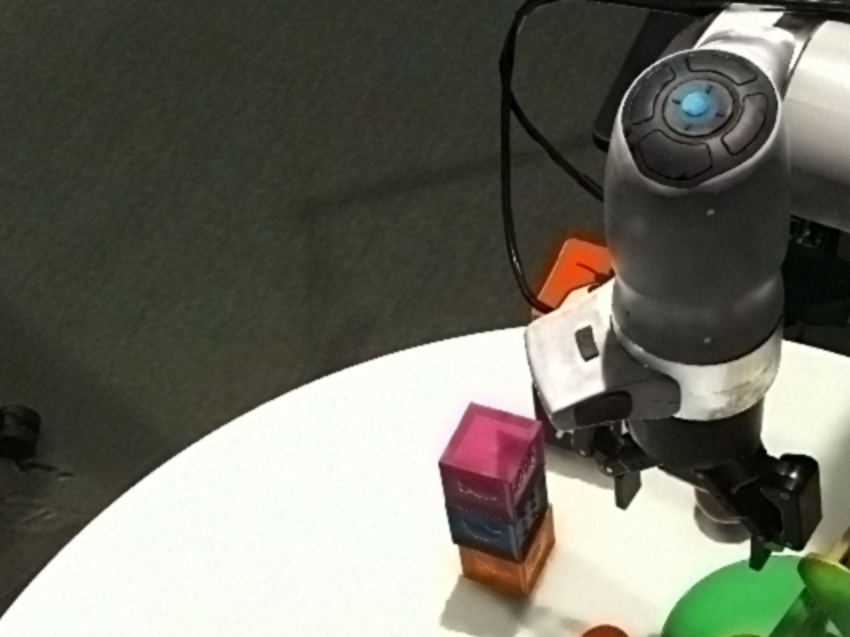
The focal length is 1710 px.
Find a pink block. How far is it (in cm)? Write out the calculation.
Location: (482, 445)
Edges: (477, 513), (507, 411)
Size in pixels = sqrt((507 - 477)^2 + (513 - 411)^2) = 106 px
Physical size: about 7.4 cm
Distance = focal length * physical size / size in pixels = 1710 * 7.4 / 106 = 119.4 cm
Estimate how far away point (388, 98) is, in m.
2.611
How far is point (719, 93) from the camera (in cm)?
75.9
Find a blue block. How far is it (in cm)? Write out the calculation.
Location: (473, 527)
Edges: (457, 544), (547, 511)
Size in pixels = sqrt((547 - 457)^2 + (544 - 511)^2) = 96 px
Physical size: about 7.0 cm
Distance = focal length * physical size / size in pixels = 1710 * 7.0 / 96 = 124.7 cm
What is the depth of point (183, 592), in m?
1.290
